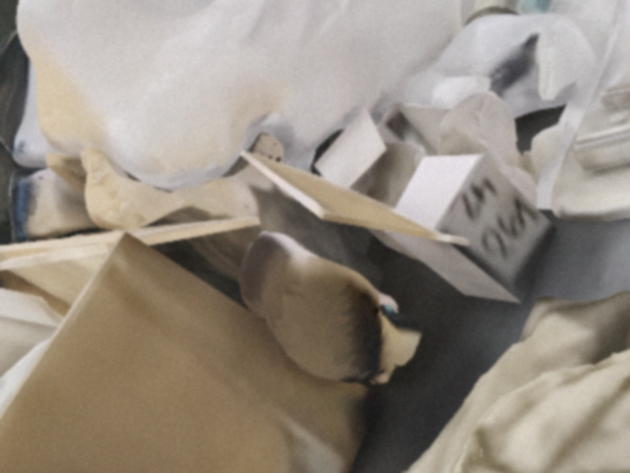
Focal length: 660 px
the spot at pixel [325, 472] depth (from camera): 266 mm.
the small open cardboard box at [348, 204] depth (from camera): 229 mm.
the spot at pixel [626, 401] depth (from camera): 146 mm.
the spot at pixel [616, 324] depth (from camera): 187 mm.
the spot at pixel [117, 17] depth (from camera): 273 mm.
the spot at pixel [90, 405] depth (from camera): 212 mm.
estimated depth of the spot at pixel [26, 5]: 270 mm.
